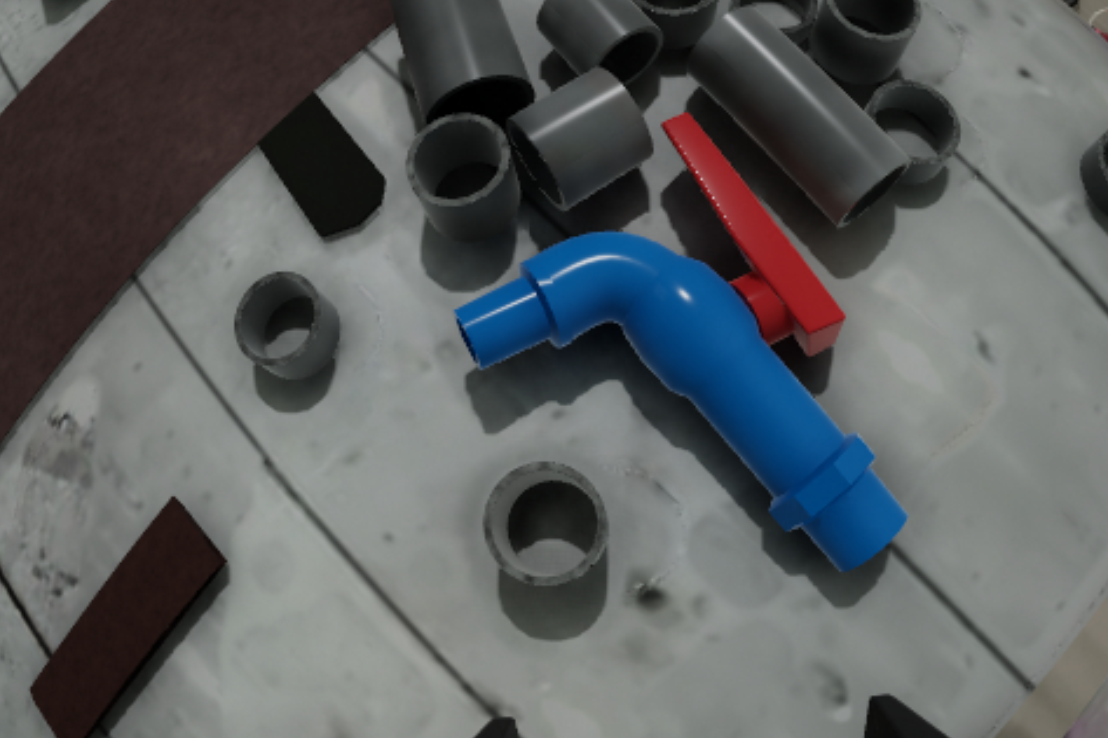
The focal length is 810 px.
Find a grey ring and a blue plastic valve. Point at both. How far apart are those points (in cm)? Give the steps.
Grey ring: pixel (537, 469), depth: about 16.2 cm
Blue plastic valve: pixel (736, 373), depth: about 16.8 cm
Gap in the image plane: about 4.5 cm
Depth gap = 16.8 - 16.2 = 0.6 cm
Distance = sqrt(gap in the image plane^2 + depth gap^2) = sqrt(4.5^2 + 0.6^2) = 4.5 cm
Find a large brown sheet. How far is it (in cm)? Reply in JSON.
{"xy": [151, 57], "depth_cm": 19.5}
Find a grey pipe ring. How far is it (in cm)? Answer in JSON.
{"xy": [425, 160], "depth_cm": 18.0}
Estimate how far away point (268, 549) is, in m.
0.177
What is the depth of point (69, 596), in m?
0.171
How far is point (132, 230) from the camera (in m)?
0.186
